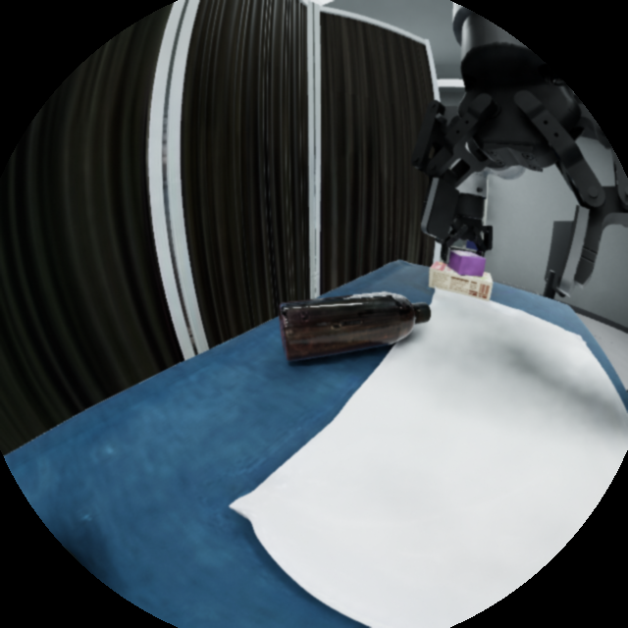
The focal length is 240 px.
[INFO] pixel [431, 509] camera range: 3.6 inches
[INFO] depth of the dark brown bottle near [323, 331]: 9.2 inches
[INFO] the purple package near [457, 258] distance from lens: 17.3 inches
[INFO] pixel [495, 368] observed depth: 8.5 inches
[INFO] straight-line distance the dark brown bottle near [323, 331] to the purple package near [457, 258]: 15.5 inches
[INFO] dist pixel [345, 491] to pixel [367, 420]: 2.7 inches
